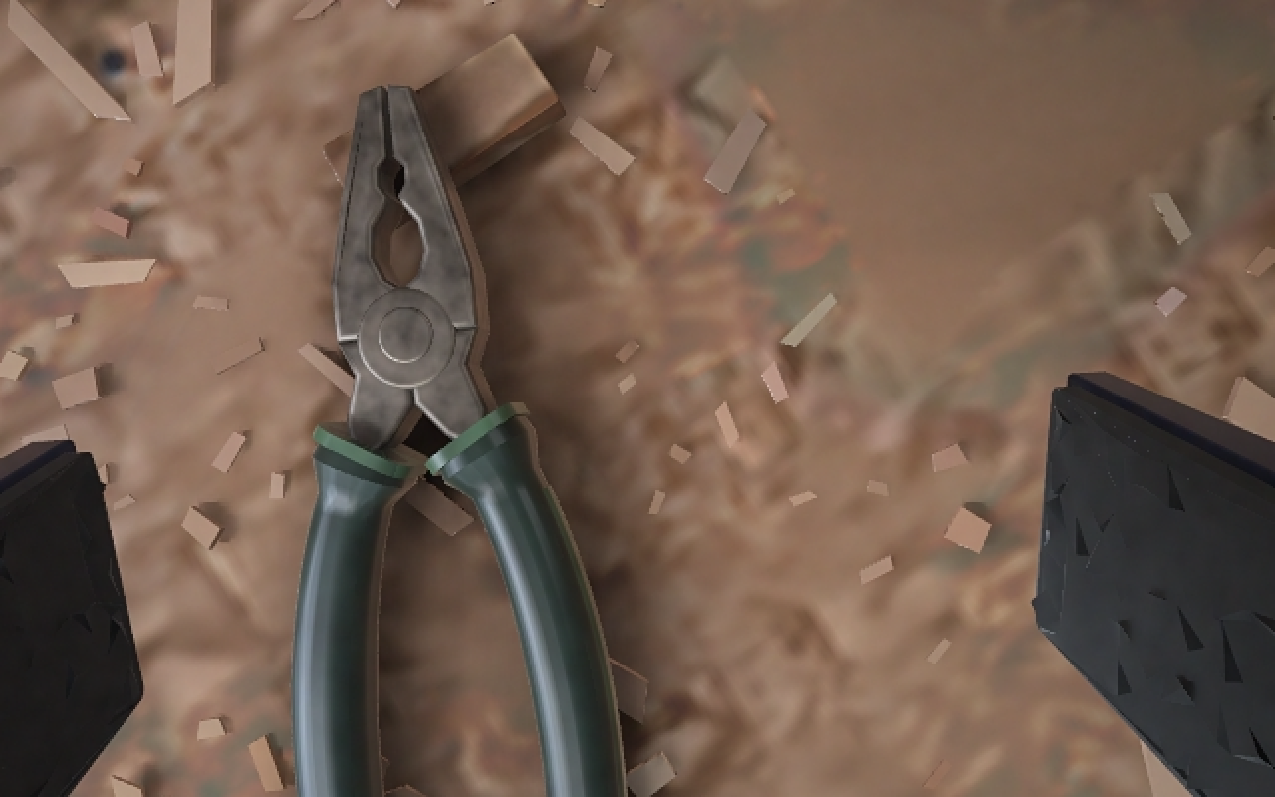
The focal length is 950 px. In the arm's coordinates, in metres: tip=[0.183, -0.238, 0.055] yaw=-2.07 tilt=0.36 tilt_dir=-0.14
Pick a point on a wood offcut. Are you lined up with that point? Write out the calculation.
Wood offcut: pixel (473, 140)
Going straight down, the gripper lands at: (655, 494)
Offset right in the image ≈ -0.028 m
Offset up in the image ≈ 0.067 m
Image right, in the arm's axes = (cos(yaw), sin(yaw)) = (cos(-2.07), sin(-2.07)) = (-0.479, -0.878)
Image up, in the arm's axes = (-sin(yaw), cos(yaw)) = (0.878, -0.479)
Move = offset right × image right + offset up × image up = -0.028 × (-0.479, -0.878) + 0.067 × (0.878, -0.479) = (0.072, -0.008) m
Target = tip + move = (0.183, -0.238) + (0.072, -0.008) = (0.255, -0.246) m
Length of the move = √(0.072² + (-0.008)²) = 0.072 m
Lined up (within 0.02 m)? 0.072 ≥ 0.02, so no
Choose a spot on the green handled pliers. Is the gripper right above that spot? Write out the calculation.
Green handled pliers: pixel (413, 327)
Going straight down, the gripper lands at: (655, 494)
Offset right in the image ≈ -0.038 m
Offset up in the image ≈ 0.032 m
Image right, in the arm's axes = (cos(yaw), sin(yaw)) = (cos(-2.07), sin(-2.07)) = (-0.479, -0.878)
Image up, in the arm's axes = (-sin(yaw), cos(yaw)) = (0.878, -0.479)
Move = offset right × image right + offset up × image up = -0.038 × (-0.479, -0.878) + 0.032 × (0.878, -0.479) = (0.046, 0.018) m
Target = tip + move = (0.183, -0.238) + (0.046, 0.018) = (0.229, -0.220) m
Length of the move = √(0.046² + 0.018²) = 0.049 m
Lined up (within 0.02 m)? 0.049 ≥ 0.02, so no
